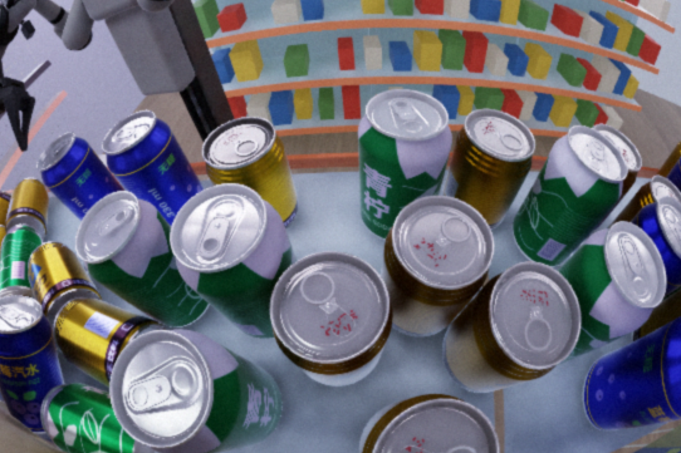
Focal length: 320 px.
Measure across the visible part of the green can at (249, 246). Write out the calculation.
True span ~ 6.1 cm
Edges: (203, 299), (278, 214)
Apparent span = sqrt((278 - 203)**2 + (299 - 214)**2) = 113 px
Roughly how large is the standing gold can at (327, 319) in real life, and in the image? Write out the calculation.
True span ~ 6.6 cm
Edges: (302, 371), (359, 257)
Apparent span = sqrt((359 - 302)**2 + (371 - 257)**2) = 127 px
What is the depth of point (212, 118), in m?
0.996
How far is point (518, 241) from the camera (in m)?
0.229
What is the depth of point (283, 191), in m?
0.253
